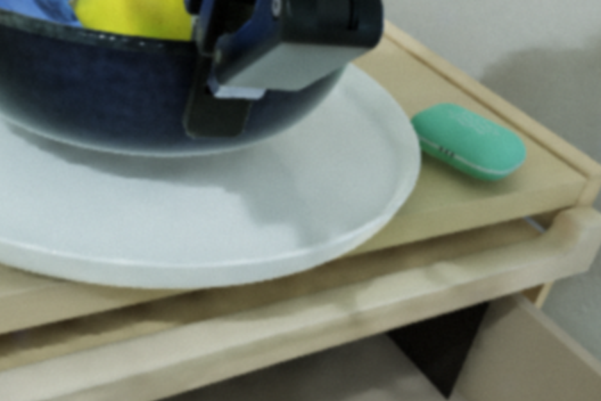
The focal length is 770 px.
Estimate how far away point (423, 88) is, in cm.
48.8
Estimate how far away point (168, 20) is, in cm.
31.4
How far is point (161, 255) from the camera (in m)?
0.280
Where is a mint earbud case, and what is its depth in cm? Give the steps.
Location: (478, 147)
Opposite edges: (415, 115), (518, 167)
Apparent size = sqrt((518 - 415)^2 + (167 - 115)^2) = 115 px
Actual size: about 5.9 cm
Distance = focal length * actual size / apparent size = 770 * 5.9 / 115 = 39.5 cm
